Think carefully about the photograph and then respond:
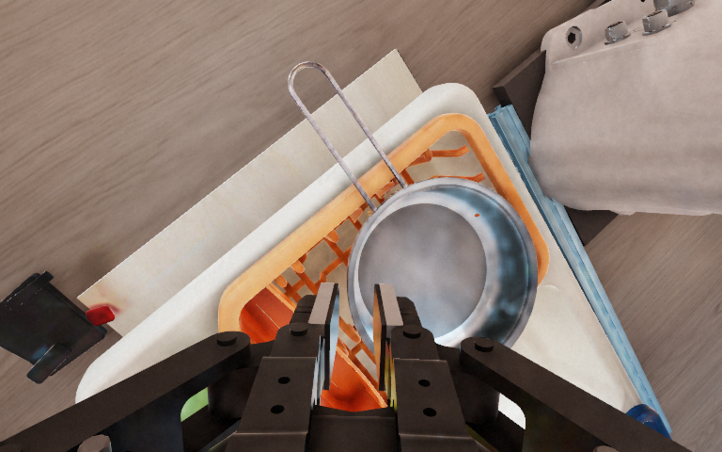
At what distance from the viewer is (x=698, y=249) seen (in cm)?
46.5

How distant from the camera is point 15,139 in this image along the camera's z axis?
240mm

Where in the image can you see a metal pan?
[473, 271]

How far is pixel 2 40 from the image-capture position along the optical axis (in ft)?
0.752

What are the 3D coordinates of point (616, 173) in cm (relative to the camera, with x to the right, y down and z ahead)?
(17.9, -3.7, 29.2)

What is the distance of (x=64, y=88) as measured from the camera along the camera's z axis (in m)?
0.243

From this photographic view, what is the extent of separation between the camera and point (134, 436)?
8.3 cm

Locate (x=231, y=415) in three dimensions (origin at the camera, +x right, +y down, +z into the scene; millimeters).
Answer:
(-34, 49, 108)

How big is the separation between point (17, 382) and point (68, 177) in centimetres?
13.6

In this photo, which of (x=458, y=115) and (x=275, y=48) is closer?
(x=458, y=115)

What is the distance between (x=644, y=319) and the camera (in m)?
0.457

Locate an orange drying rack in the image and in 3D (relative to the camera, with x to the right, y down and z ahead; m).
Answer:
(274, 303), at (-0.046, 0.041, 0.221)

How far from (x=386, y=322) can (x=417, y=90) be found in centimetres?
23.1

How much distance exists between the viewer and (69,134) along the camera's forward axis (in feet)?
0.813

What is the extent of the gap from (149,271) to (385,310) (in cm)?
20.4

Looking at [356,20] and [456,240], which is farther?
[356,20]

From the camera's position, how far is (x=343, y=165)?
18.5 centimetres

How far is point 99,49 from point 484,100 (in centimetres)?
27.1
